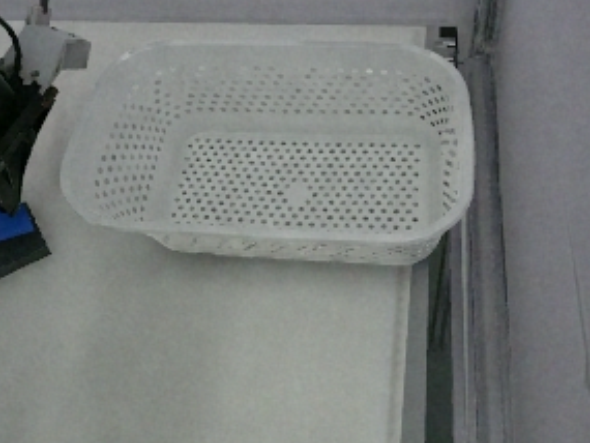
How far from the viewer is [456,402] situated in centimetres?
61.2

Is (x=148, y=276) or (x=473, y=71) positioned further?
(x=473, y=71)

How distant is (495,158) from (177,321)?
0.398m

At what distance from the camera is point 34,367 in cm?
60.3

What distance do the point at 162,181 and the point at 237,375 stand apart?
0.224 meters

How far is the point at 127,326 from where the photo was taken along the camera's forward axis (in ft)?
2.047

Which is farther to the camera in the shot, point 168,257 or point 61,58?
point 168,257

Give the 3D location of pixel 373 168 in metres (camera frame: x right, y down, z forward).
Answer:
(0.077, -0.052, 0.714)

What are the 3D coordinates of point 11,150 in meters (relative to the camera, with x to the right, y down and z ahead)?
(-0.241, -0.061, 0.601)

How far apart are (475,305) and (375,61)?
249 mm

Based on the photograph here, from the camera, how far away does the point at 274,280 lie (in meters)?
0.645

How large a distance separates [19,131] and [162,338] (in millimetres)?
216

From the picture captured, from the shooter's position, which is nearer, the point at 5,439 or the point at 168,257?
the point at 5,439

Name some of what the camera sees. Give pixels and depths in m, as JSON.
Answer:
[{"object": "white plastic basket", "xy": [208, 121], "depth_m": 0.758}]

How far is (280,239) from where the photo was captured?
0.555 metres

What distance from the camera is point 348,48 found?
2.273 ft

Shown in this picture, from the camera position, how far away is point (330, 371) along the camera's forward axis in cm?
58.5

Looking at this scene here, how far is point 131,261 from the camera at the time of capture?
0.668 m
